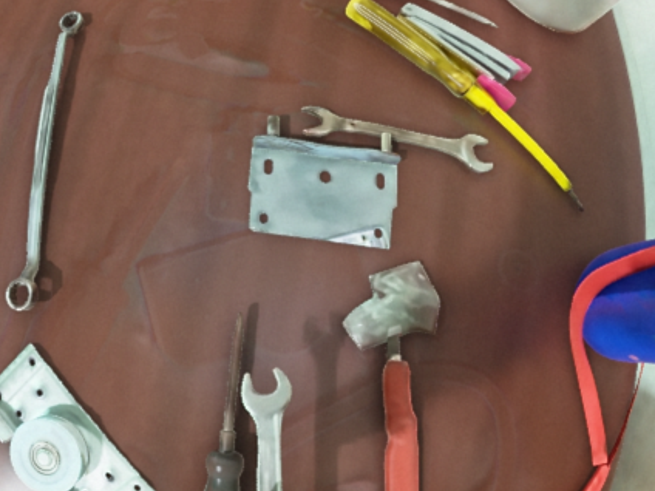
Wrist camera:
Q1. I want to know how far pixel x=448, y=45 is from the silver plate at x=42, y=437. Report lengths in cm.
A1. 34.5 centimeters.

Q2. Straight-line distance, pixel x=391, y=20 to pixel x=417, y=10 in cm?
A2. 2.7 centimeters.

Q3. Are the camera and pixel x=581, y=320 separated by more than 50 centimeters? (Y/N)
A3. N.

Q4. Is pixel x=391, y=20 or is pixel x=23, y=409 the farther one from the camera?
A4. Pixel x=391, y=20.

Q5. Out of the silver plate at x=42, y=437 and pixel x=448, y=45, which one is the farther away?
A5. Pixel x=448, y=45.

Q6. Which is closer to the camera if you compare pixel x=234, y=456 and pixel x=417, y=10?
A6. Pixel x=234, y=456.

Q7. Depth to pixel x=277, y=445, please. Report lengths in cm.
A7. 17.5 centimeters.

